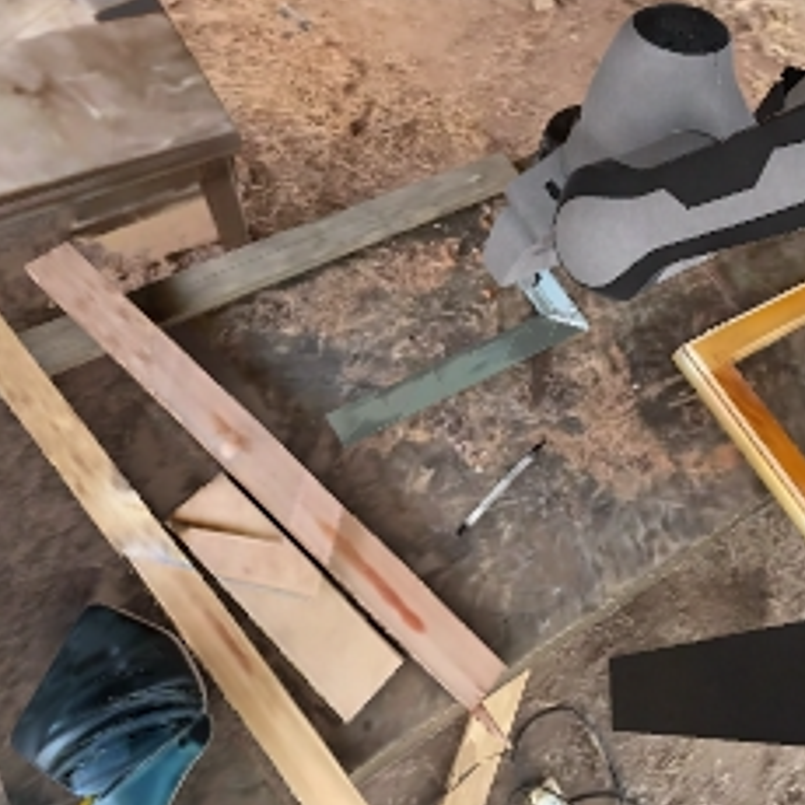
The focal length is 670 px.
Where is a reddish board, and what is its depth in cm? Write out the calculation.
Pixel: (148, 344)
Endpoints: (47, 252), (489, 690)
Apparent size = sqrt((489 - 47)^2 + (690 - 252)^2) = 622 px
Actual size: about 59.7 cm
Distance = focal length * actual size / apparent size = 670 * 59.7 / 622 = 64.3 cm
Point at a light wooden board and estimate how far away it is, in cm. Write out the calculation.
Pixel: (218, 530)
Endpoints: (189, 497), (377, 692)
Apparent size = sqrt((377 - 189)^2 + (692 - 497)^2) = 271 px
Actual size: about 24.3 cm
Distance = focal length * actual size / apparent size = 670 * 24.3 / 271 = 60.1 cm
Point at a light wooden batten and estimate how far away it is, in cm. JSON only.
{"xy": [159, 568], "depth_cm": 57.5}
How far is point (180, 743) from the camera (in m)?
0.502
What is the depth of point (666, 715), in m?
1.126
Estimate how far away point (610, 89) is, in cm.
50.0
